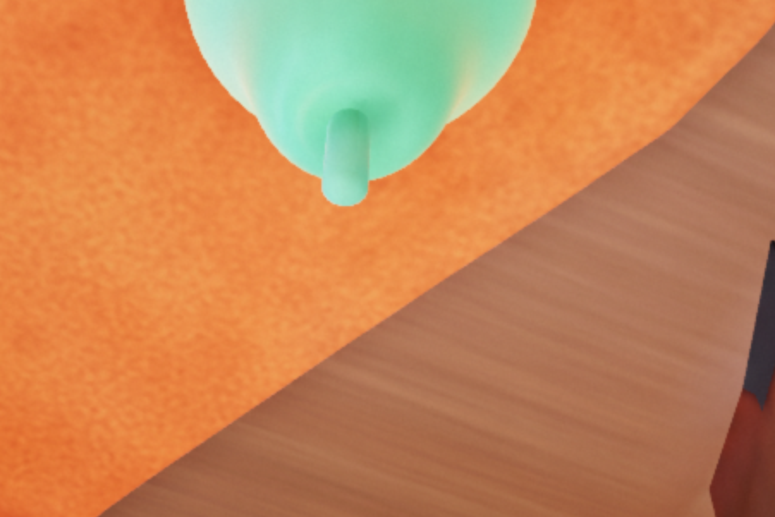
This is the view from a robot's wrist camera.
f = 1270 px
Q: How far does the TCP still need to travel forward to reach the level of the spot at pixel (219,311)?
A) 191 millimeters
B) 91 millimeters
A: B)
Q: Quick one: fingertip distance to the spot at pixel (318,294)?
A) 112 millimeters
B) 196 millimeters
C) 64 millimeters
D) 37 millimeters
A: A)
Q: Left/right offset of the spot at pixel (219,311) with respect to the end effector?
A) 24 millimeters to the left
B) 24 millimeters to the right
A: A)
